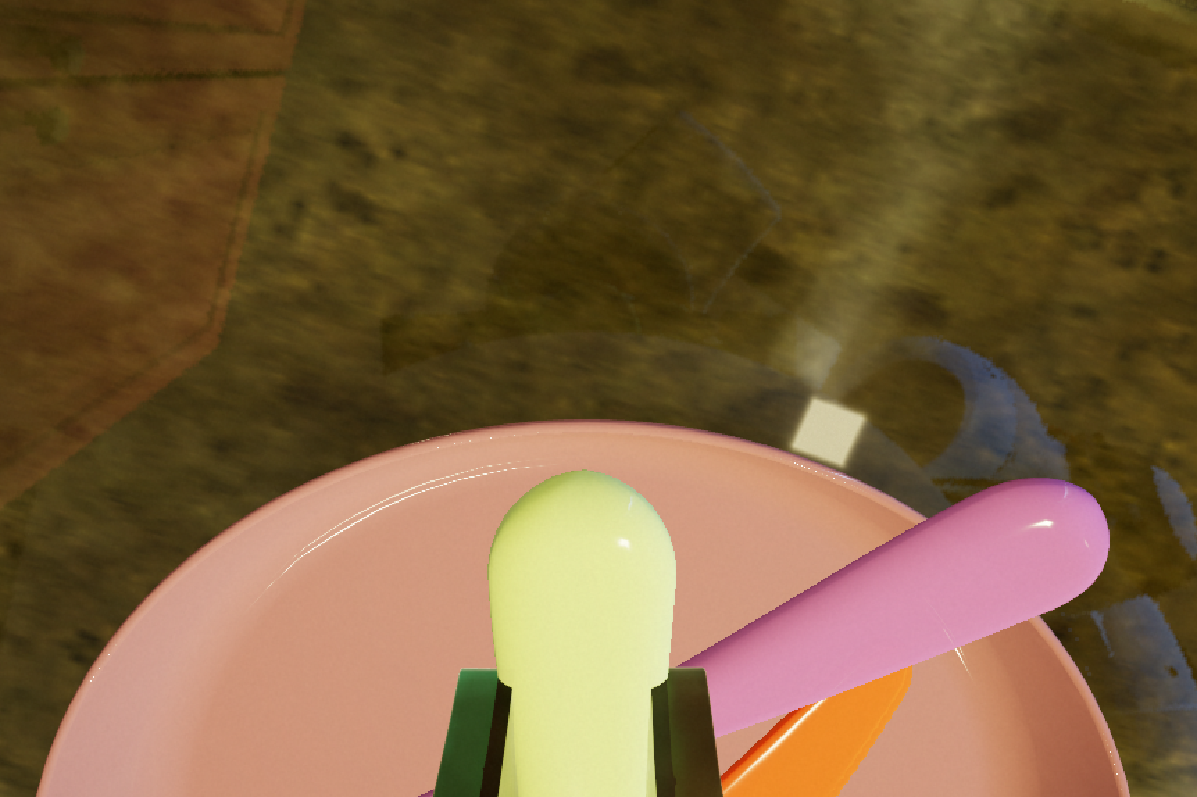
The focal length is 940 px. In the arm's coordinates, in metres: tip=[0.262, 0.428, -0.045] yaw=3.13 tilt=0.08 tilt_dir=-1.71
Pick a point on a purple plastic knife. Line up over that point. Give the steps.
Purple plastic knife: at (953, 579)
Spot straight below the gripper: (587, 560)
Error right in the image ≈ 0.053 m
Error up in the image ≈ 0.012 m (measured in the arm's xy plane; from this camera angle, the point appears below the landing spot)
Image right, in the arm's axes = (cos(yaw), sin(yaw)) = (cos(3.13), sin(3.13)) = (-1.000, 0.012)
Image up, in the arm's axes = (-sin(yaw), cos(yaw)) = (-0.012, -1.000)
Move = error right * image right + error up * image up = 0.053 * (-1.000, 0.012) + 0.012 * (-0.012, -1.000) = (-0.053, -0.011) m
New position = tip + move = (0.262, 0.428) + (-0.053, -0.011) = (0.209, 0.417) m
Length of the move = sqrt((-0.053)^2 + (-0.011)^2) = 0.054 m
Lined up already (within 0.02 m)? 0.054 >= 0.02, so no
